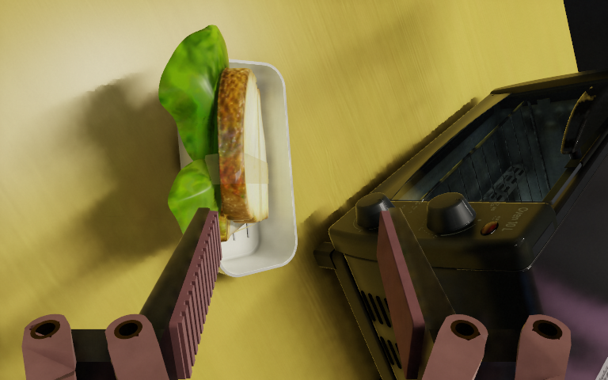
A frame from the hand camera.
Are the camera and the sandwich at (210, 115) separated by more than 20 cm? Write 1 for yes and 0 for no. 1
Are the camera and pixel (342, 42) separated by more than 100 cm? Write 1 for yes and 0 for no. 0
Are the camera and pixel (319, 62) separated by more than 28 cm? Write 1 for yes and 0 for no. 1
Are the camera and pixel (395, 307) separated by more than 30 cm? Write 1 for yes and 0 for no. 0
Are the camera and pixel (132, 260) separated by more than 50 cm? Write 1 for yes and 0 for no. 0
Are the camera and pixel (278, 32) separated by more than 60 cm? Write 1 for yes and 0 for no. 0
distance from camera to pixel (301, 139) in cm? ~45.3 cm
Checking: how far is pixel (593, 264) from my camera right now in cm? ~38.2 cm
